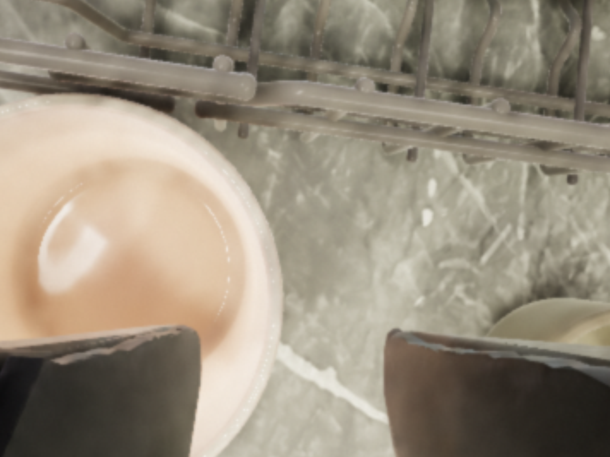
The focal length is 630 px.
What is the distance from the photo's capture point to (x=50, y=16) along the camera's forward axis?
215 millimetres

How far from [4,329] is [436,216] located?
0.150 meters

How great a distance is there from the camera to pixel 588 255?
9.45 inches

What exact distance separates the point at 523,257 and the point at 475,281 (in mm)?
20

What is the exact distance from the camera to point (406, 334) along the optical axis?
0.091 meters

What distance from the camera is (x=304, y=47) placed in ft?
0.740

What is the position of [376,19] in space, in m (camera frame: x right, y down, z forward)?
(0.026, -0.075, 0.229)

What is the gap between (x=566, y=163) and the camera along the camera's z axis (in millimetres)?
173

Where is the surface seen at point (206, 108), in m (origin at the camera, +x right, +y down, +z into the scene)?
(-0.025, -0.030, 0.159)

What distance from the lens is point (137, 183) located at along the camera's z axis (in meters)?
0.212

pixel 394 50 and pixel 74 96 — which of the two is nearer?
pixel 74 96

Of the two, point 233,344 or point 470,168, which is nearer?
point 233,344

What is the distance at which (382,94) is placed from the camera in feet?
0.423

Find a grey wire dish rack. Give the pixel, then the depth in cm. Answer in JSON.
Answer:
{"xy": [156, 88], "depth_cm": 13.4}

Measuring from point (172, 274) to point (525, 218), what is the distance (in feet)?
0.425

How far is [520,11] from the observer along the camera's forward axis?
235mm

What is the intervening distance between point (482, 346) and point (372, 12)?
18.7cm

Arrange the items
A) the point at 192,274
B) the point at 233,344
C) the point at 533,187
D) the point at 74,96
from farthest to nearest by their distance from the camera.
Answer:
the point at 533,187
the point at 192,274
the point at 233,344
the point at 74,96
